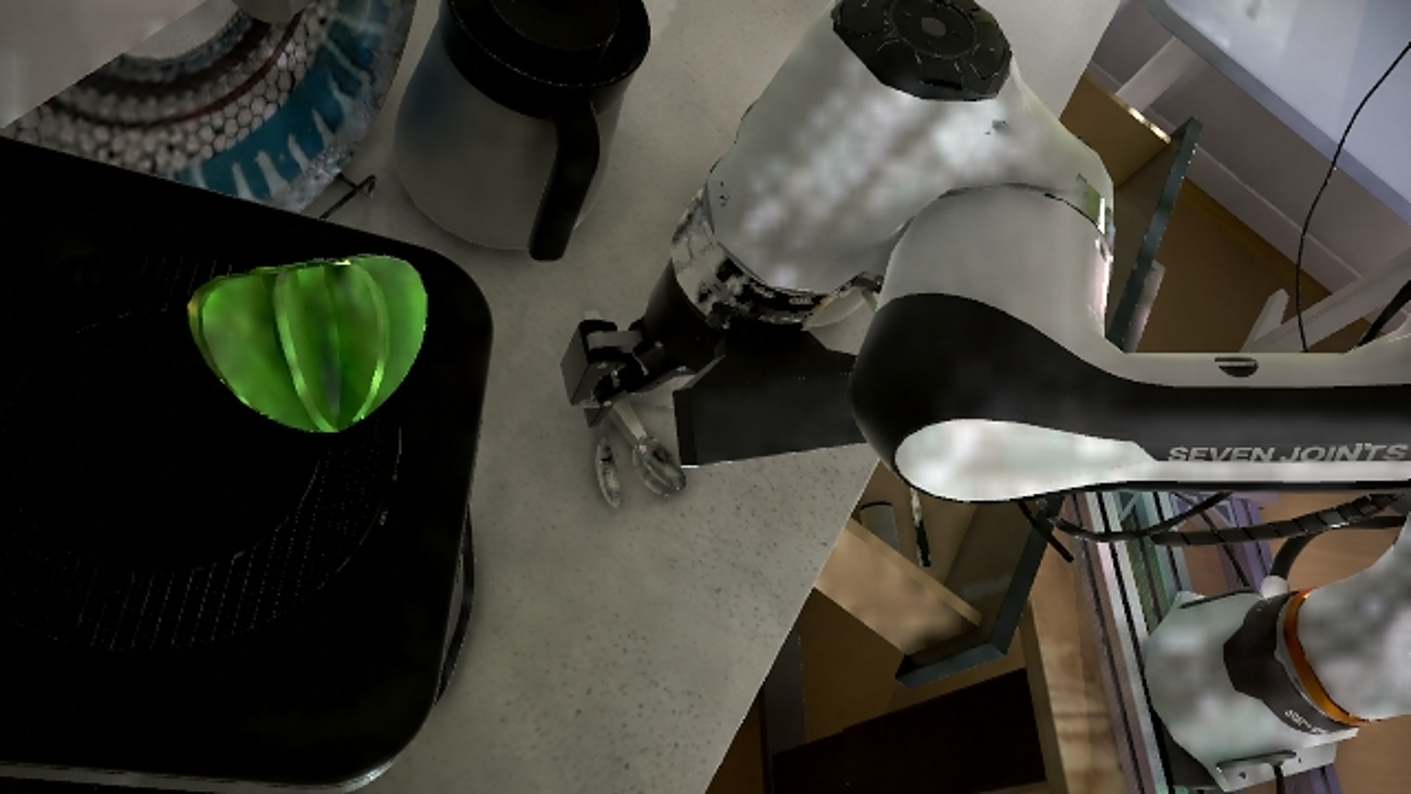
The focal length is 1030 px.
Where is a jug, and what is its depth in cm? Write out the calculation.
Pixel: (483, 181)
Edges: (412, 72), (612, 140)
Span in pixels = √((612 − 412)² + (140 − 72)²) = 211 px
Actual span ≈ 14.0 cm
Depth = focal length × actual span ÷ span in pixels = 1030 × 14.0 ÷ 211 = 68.3 cm
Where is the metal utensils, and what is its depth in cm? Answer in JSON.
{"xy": [664, 477], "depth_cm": 72.2}
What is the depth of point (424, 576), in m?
0.295
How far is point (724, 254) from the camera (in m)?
0.481
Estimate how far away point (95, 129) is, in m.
0.570
